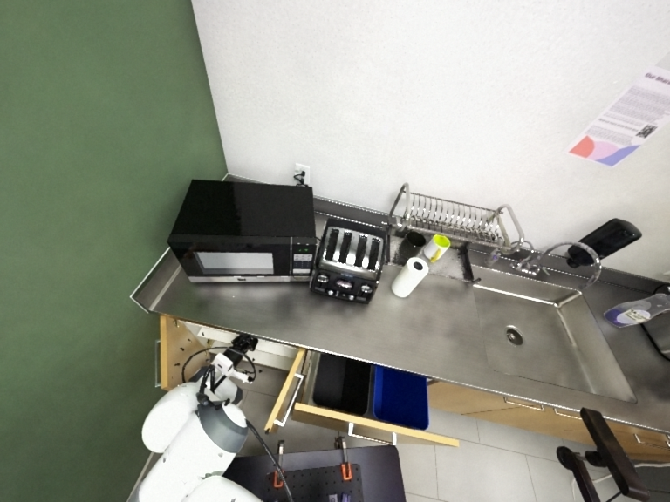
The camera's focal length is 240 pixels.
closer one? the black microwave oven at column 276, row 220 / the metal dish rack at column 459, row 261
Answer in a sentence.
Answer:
Between the black microwave oven at column 276, row 220 and the metal dish rack at column 459, row 261, the one closer to the camera is the black microwave oven.
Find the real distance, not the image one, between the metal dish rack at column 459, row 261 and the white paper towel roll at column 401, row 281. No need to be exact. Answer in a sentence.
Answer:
A string stretched from the metal dish rack at column 459, row 261 to the white paper towel roll at column 401, row 281 would measure 41 cm.
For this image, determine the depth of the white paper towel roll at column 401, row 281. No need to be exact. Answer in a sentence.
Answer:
From where the picture was taken, the white paper towel roll at column 401, row 281 is about 104 cm away.
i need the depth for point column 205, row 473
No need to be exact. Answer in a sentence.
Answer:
Relative to the camera, point column 205, row 473 sits at a depth of 43 cm.
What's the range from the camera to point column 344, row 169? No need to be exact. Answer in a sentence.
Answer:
The camera is separated from point column 344, row 169 by 115 cm.
